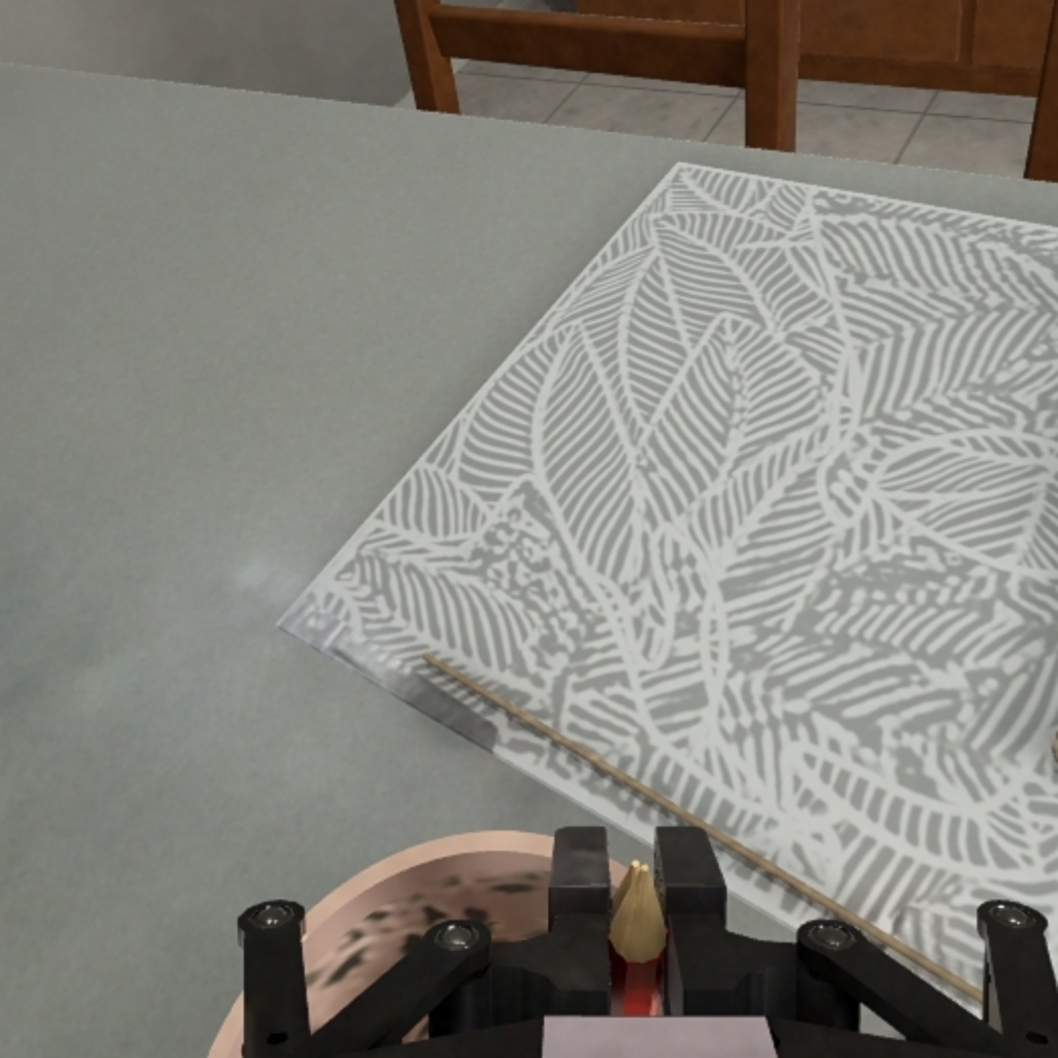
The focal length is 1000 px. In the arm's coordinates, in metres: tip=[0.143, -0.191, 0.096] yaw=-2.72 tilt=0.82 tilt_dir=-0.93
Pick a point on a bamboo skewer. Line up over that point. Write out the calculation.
Bamboo skewer: pixel (545, 730)
Spot straight below the gripper: (682, 974)
Offset right in the image ≈ -0.050 m
Offset up in the image ≈ 0.095 m
Image right, in the arm's axes = (cos(yaw), sin(yaw)) = (cos(-2.72), sin(-2.72)) = (-0.912, -0.409)
Image up, in the arm's axes = (-sin(yaw), cos(yaw)) = (0.409, -0.912)
Move = offset right × image right + offset up × image up = -0.050 × (-0.912, -0.409) + 0.095 × (0.409, -0.912) = (0.084, -0.066) m
Target = tip + move = (0.143, -0.191) + (0.084, -0.066) = (0.227, -0.257) m
Length of the move = √(0.084² + (-0.066)²) = 0.107 m
Lined up before moving (within 0.02 m)? 0.107 ≥ 0.02, so no
